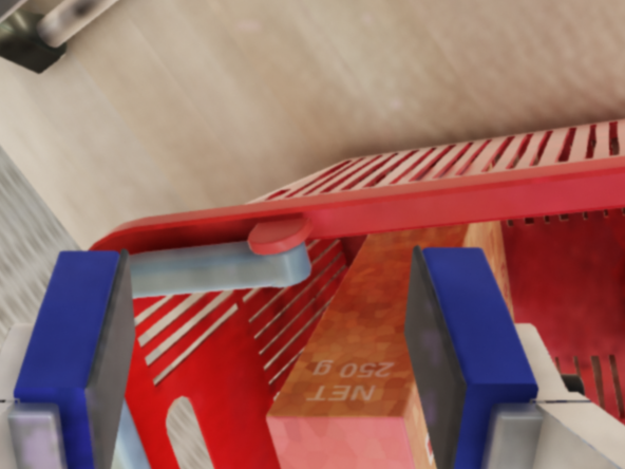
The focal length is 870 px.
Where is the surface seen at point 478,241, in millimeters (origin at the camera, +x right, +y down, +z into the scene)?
(56, 2, 299)

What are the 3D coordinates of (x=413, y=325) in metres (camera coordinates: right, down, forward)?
(0.017, 0.015, 0.147)

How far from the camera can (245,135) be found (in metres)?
0.366

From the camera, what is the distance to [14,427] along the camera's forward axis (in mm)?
113

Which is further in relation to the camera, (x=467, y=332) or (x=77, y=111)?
(x=77, y=111)

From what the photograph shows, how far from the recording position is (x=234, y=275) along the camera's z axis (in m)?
0.214

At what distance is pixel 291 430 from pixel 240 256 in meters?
0.044

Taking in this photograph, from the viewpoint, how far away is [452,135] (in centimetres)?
34.1

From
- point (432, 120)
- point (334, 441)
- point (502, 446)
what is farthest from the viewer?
point (432, 120)

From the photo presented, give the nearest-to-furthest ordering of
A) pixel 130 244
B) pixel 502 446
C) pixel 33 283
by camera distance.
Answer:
pixel 502 446 < pixel 130 244 < pixel 33 283

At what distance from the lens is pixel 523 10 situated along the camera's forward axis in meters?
0.313

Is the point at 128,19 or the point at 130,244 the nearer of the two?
the point at 130,244

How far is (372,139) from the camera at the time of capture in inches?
13.82

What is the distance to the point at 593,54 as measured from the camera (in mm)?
314

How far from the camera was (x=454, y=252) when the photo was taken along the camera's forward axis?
0.145 meters

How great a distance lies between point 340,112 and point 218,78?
54 millimetres

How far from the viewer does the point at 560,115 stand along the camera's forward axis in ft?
1.071

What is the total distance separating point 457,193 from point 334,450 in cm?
6.7

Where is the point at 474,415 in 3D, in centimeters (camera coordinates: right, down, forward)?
(2.2, 2.4, 11.9)

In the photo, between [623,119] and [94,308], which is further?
[623,119]

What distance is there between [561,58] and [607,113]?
2.6cm

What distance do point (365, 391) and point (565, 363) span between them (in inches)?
7.11

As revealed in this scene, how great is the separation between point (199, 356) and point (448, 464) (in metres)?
0.177
